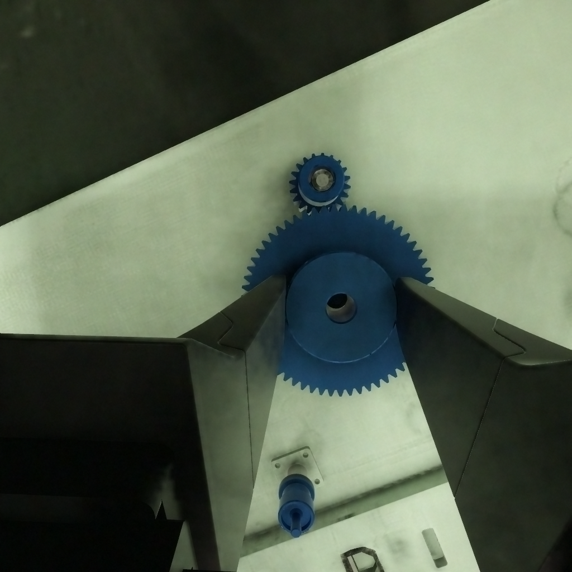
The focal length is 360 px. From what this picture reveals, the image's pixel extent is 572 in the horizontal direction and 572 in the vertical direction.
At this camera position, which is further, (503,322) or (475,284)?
(475,284)

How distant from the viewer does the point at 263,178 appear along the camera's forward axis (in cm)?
14.0

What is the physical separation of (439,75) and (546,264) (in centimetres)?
8.2

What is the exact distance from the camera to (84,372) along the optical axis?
3.9 centimetres

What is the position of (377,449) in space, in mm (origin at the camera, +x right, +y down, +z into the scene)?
(38, 67, 148)

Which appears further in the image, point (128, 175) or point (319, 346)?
point (128, 175)

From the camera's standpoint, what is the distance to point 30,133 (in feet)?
0.49

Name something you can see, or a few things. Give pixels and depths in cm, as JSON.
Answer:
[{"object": "large blue gear", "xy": [365, 276], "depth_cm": 10.5}, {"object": "small blue cylinder", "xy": [296, 490], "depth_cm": 12.8}]

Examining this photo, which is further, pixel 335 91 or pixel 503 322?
pixel 335 91

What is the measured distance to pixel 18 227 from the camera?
5.74 inches

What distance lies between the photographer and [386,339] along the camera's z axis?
0.11 meters

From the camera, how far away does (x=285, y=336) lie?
0.387 feet

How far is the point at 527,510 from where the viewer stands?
55mm

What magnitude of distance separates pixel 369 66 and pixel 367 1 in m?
0.03

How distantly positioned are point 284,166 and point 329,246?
0.04 m

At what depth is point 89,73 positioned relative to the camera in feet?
0.48

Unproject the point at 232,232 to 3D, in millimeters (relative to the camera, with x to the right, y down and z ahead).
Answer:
(-21, -21, 143)

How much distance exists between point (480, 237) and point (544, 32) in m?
0.08
